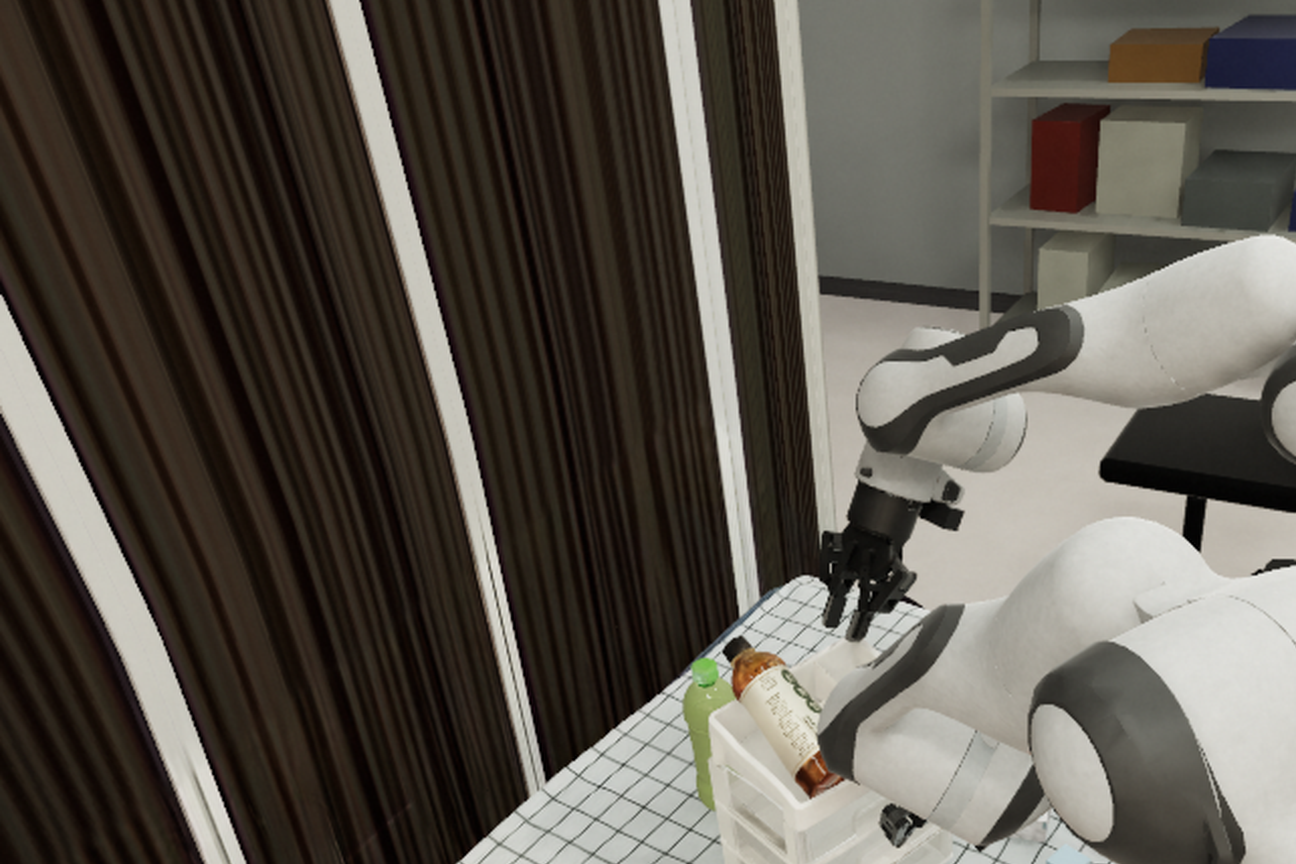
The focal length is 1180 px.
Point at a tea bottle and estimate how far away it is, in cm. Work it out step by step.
Pixel: (800, 711)
Endpoints: (742, 652), (836, 785)
Span in the image = sqrt((836 - 742)**2 + (785 - 652)**2) = 163 px
True span ~ 17.5 cm
Depth = focal length * true span / span in the image = 1180 * 17.5 / 163 = 126.7 cm
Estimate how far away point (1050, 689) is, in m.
0.547
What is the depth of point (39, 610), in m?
1.148
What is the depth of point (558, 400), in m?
1.693
